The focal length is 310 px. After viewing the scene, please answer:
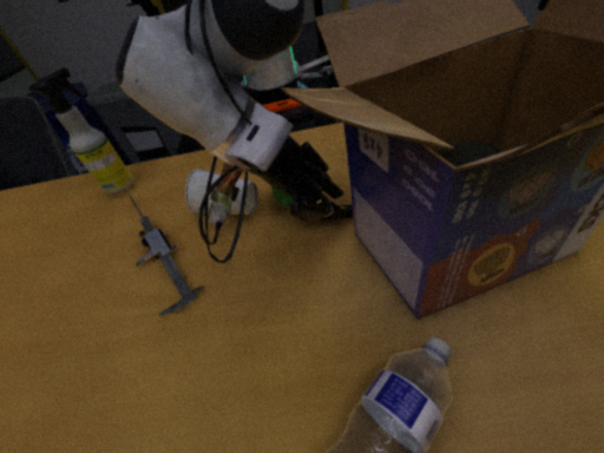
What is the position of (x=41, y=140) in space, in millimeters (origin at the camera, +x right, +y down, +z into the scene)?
(-697, -229, 831)

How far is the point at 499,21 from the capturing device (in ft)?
1.16

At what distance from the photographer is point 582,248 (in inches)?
16.33

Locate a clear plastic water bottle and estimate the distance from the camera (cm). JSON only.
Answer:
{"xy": [404, 421], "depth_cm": 25.8}

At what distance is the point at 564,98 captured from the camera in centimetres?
35.2

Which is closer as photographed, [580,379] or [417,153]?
[417,153]

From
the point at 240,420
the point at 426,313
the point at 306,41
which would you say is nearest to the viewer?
the point at 240,420

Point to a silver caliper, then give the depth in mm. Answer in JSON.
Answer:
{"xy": [152, 242], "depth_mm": 548}

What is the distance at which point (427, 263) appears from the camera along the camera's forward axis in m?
0.31

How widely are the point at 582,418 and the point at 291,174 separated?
0.40m

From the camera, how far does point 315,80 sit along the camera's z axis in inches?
39.43

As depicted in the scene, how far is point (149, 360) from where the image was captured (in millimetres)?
406

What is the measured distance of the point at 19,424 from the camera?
0.38 meters

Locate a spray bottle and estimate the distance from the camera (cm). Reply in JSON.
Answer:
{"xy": [112, 175], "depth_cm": 67.6}

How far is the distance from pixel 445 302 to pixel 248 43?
36.2 centimetres

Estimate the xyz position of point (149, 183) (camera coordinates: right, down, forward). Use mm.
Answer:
(-354, -100, 719)

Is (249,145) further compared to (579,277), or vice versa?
(579,277)

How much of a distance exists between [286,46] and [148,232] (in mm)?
409

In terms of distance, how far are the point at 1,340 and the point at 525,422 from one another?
27.17 inches

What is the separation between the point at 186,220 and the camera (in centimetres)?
60.0
